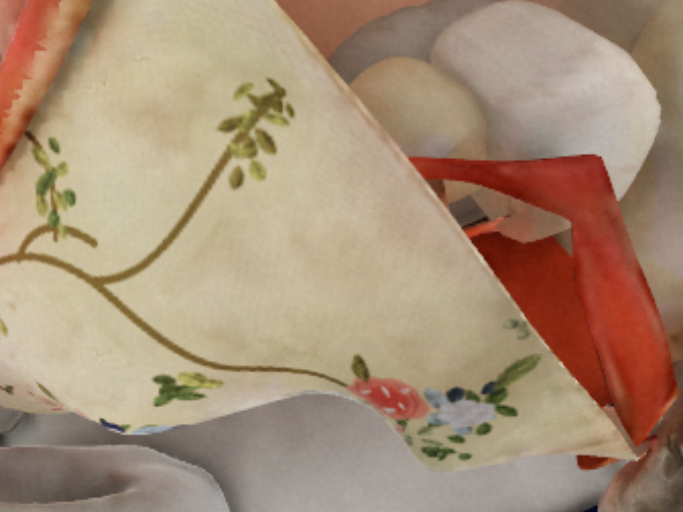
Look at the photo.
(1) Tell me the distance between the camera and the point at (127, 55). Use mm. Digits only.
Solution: 93
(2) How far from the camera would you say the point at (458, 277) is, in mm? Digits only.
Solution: 97
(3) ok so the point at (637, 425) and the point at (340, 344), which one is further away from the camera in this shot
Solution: point at (637, 425)
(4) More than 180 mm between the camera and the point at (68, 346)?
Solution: no
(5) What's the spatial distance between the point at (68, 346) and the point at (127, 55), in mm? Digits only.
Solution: 76
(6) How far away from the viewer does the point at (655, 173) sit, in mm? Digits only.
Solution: 191
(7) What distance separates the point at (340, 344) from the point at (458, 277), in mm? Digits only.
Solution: 32
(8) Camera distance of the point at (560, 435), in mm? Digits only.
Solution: 124
